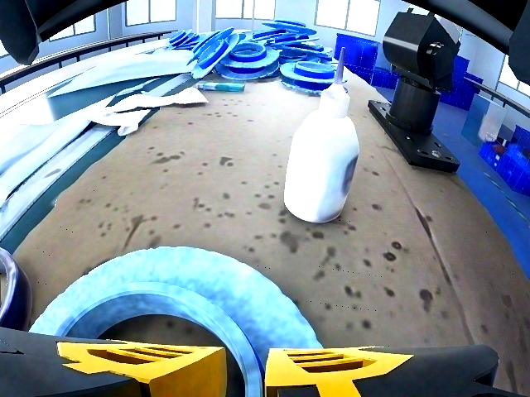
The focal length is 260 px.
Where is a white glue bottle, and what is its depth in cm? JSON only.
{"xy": [335, 163], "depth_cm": 14.1}
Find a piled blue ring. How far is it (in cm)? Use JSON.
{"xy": [310, 48], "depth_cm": 53.6}
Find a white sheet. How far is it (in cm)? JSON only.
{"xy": [138, 67], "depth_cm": 60.0}
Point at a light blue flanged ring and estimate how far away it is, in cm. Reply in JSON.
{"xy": [174, 290], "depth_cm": 8.7}
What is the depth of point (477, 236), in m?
0.168
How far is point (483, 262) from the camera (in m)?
0.145
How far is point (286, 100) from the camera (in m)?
0.389
